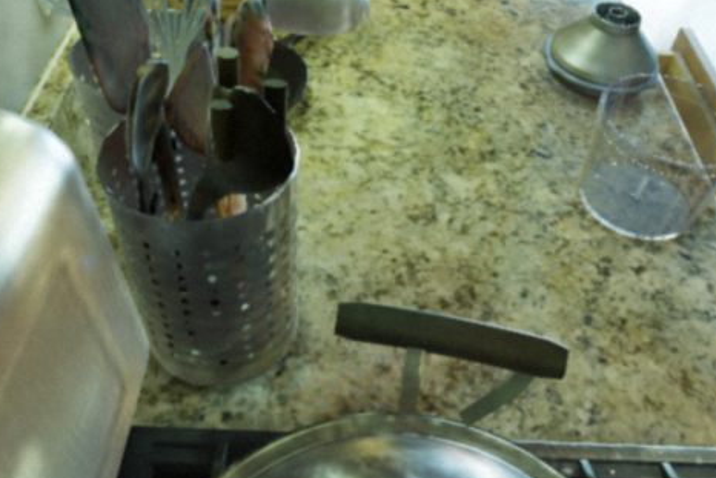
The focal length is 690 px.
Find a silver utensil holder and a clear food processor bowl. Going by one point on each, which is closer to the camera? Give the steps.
Silver utensil holder: at (274, 308), depth ~ 47.9 cm
Clear food processor bowl: at (670, 122), depth ~ 68.9 cm
Comparison: 47.9 < 68.9
Closer to the camera: silver utensil holder
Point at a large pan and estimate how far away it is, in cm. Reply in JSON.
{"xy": [371, 329], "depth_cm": 40.4}
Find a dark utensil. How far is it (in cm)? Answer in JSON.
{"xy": [243, 139], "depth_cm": 28.8}
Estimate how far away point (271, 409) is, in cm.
51.3
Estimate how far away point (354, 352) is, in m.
0.552
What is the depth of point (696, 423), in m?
0.531
